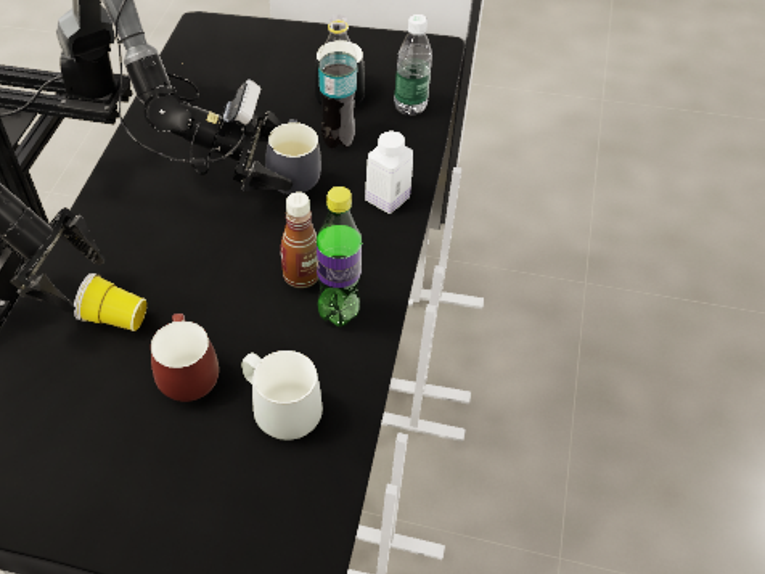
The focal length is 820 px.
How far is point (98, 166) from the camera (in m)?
1.471
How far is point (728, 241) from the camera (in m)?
2.267
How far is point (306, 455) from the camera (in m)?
1.099
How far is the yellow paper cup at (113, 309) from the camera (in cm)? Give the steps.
Actual size: about 9.9 cm
Edges: (82, 293), (141, 323)
Size in the image = sqrt((141 - 82)^2 + (323 - 293)^2) = 66 px
Distance = focal length * actual size / size in the image = 820 * 9.9 / 66 = 123.0 cm
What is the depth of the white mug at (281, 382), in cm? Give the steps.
Actual size: about 11.9 cm
Edges: (275, 352), (294, 438)
Size in the image = sqrt((294 - 275)^2 + (438 - 352)^2) = 88 px
Distance = focal length * actual size / size in the image = 820 * 11.9 / 88 = 110.9 cm
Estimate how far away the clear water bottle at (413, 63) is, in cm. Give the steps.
Actual size: about 14.9 cm
Edges: (410, 115), (416, 34)
Size in the image = sqrt((416 - 410)^2 + (115 - 34)^2) = 81 px
Distance = focal length * actual size / size in the image = 820 * 14.9 / 81 = 150.8 cm
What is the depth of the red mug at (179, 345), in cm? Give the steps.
Actual size: about 12.7 cm
Edges: (172, 315), (193, 400)
Size in the image = sqrt((193 - 172)^2 + (400 - 315)^2) = 88 px
Distance = focal length * actual size / size in the image = 820 * 12.7 / 88 = 118.3 cm
